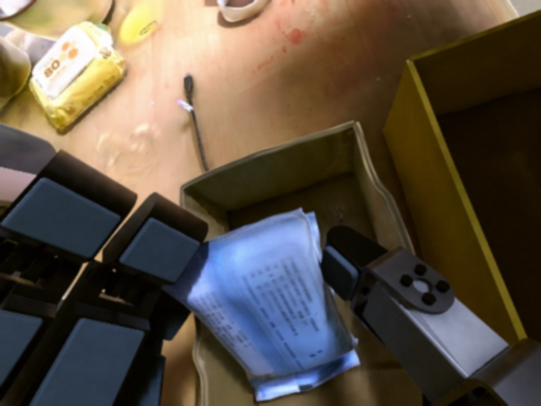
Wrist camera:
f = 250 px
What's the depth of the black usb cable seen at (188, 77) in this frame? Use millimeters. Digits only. 304
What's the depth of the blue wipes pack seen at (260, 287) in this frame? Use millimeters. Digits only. 111
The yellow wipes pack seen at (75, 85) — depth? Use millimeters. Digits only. 330
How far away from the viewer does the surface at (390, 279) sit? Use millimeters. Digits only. 88
